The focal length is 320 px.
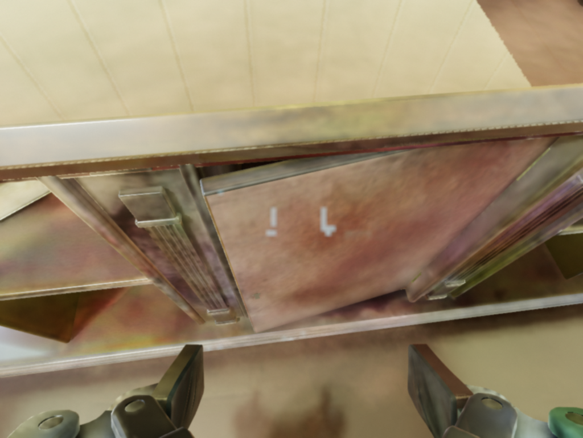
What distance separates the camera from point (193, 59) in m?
0.094

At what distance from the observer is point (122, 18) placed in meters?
0.103

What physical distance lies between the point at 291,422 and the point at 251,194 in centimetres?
23.5

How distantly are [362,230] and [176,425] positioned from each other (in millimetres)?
112

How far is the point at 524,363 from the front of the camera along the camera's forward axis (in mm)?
292

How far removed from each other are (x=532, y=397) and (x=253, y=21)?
0.354 m

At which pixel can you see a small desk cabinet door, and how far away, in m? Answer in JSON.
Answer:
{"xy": [283, 230], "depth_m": 0.138}

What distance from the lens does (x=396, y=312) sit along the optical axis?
1.009 ft

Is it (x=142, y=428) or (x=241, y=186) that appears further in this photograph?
(x=241, y=186)

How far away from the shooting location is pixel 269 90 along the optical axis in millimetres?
88

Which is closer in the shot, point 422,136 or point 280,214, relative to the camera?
point 422,136

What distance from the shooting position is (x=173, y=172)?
11.3 cm

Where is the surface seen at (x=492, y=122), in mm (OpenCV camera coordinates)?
(57, -27, 92)

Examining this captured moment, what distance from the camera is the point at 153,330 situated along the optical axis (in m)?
0.294

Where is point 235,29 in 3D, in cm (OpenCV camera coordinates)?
(-1.8, -5.9, 10.2)

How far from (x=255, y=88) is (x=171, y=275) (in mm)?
140

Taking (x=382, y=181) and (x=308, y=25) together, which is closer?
(x=308, y=25)

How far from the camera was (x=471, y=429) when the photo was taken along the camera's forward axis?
0.265 feet
